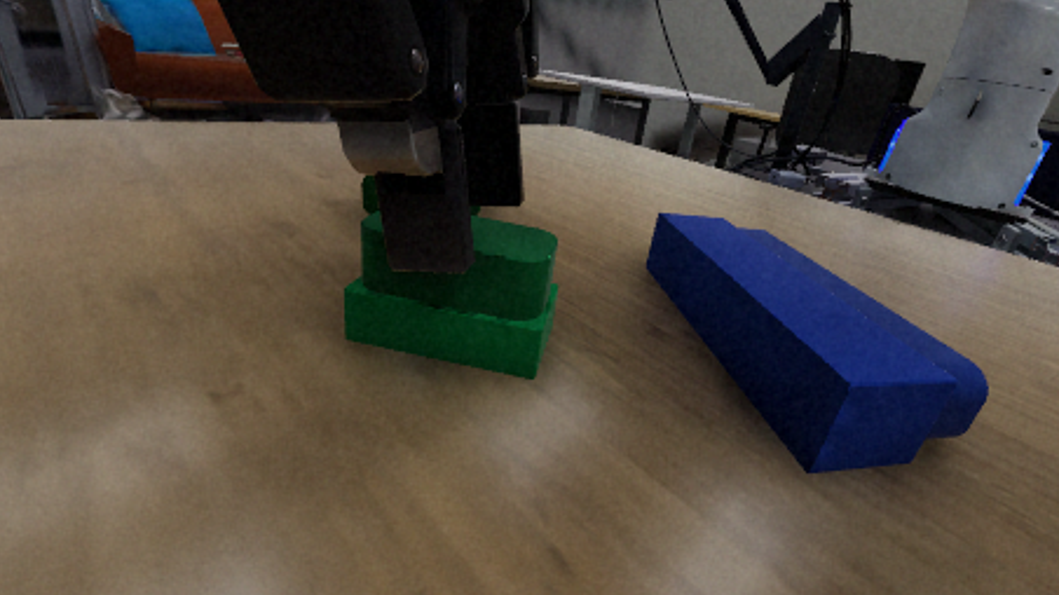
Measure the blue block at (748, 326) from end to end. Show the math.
True size ≈ 12.7 cm
Endpoints: (646, 262), (926, 440)
Size in the image = √((926 - 646)² + (440 - 262)²) = 332 px
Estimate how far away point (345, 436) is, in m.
0.110
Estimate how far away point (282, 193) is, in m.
0.249
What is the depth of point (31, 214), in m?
0.184
